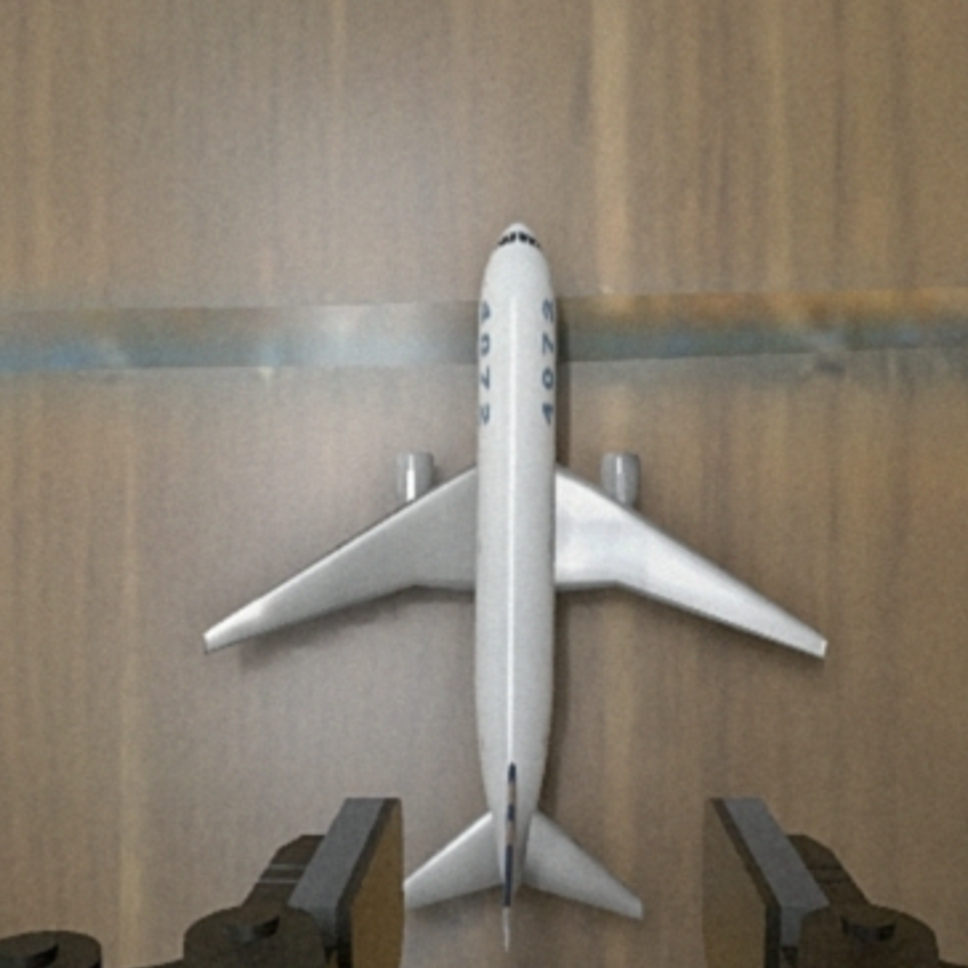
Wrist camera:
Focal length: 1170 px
How far should the end effector advance along its axis to be level with the toy aeroplane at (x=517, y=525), in cm?
Answer:
9.4 cm
What direction, left or right, puts the gripper in line with point (x=147, y=227)?
Answer:
left
gripper to point (x=506, y=363) move?? left right up down fwd back
In cm, please.
Answer:
0.8 cm to the left, then 7.0 cm up, then 10.0 cm forward
After going 27 cm forward, am I still short of point (x=147, y=227)? (Y/N)
Answer:
N
How far across, left or right, is the toy aeroplane from the jaws, in cm?
Answer:
0.6 cm to the left
